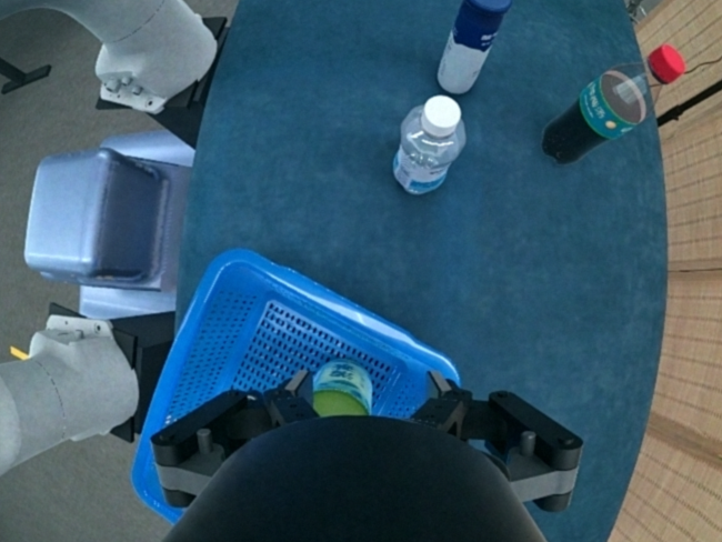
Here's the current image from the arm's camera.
depth reading for the dark drink bottle @ (x=635, y=98) = 9 in
direct distance pixel (x=442, y=521)–the clear water bottle @ (x=427, y=159) = 12 in
line length the blue basket @ (x=260, y=280) to the dark drink bottle @ (x=635, y=98) = 16 in
viewer distance to pixel (x=511, y=500) = 2 in
